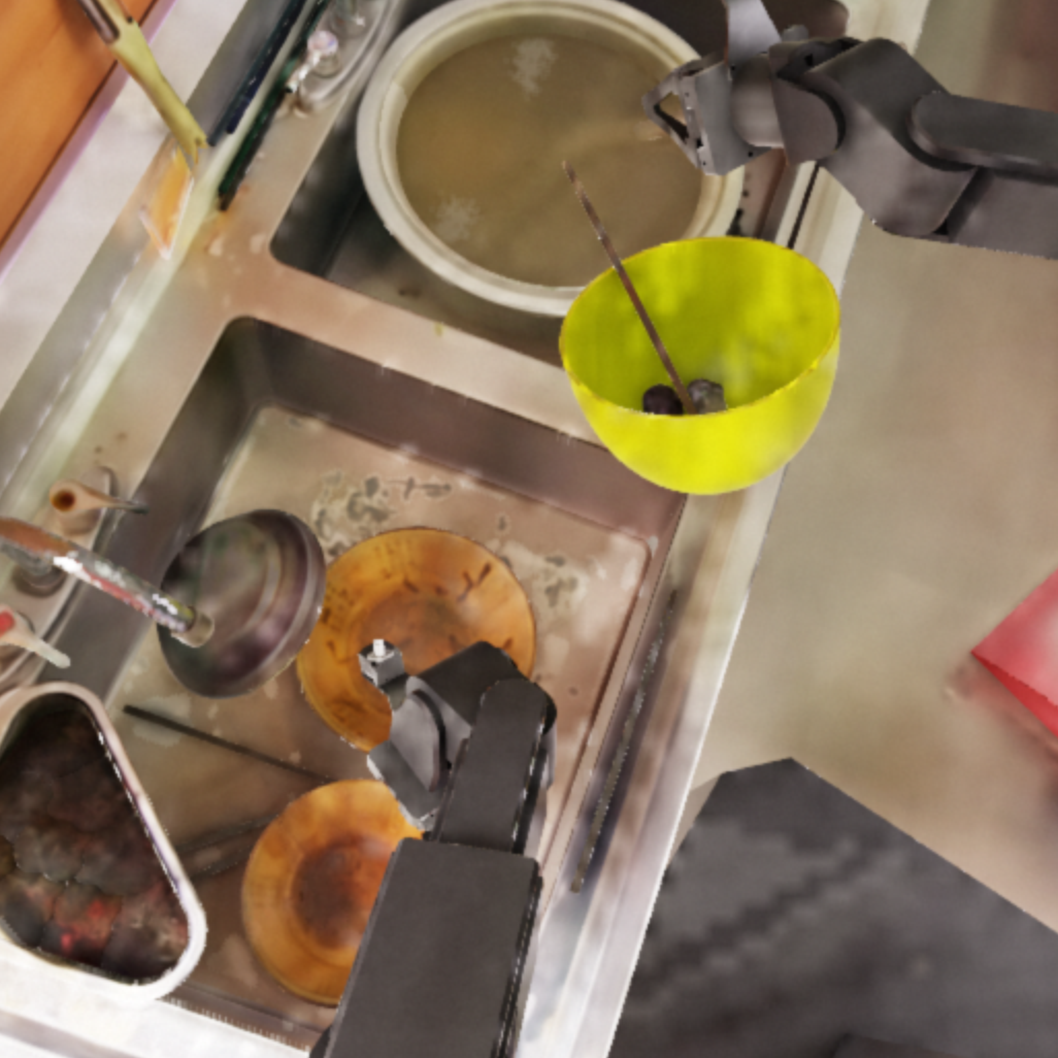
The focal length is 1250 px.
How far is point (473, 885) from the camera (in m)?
0.673
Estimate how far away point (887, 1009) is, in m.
1.414
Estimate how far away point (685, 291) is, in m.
1.038
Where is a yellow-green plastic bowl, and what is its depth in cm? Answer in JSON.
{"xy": [737, 339], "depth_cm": 105.3}
